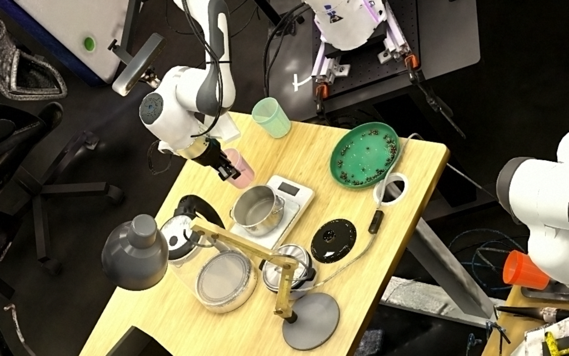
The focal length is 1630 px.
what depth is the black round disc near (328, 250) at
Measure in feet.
approx. 12.5 ft
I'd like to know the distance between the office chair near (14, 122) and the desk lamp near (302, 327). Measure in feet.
approx. 5.9 ft
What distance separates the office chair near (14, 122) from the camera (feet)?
approx. 17.0 ft
